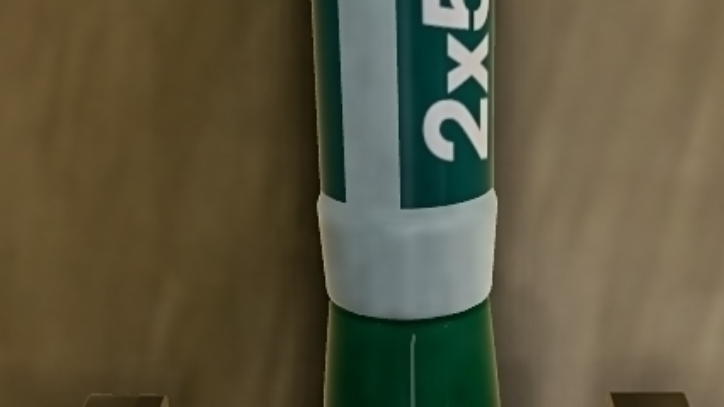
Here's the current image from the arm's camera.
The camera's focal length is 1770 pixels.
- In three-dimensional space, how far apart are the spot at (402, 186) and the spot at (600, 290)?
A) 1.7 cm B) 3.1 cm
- B) 3.1 cm
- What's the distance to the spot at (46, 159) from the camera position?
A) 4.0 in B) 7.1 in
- B) 7.1 in
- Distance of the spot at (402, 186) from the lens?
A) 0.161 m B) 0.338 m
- A) 0.161 m
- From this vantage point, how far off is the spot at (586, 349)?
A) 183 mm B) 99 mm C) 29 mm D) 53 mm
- A) 183 mm
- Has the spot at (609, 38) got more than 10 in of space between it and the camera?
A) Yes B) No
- B) No
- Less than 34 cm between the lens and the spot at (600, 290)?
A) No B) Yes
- B) Yes
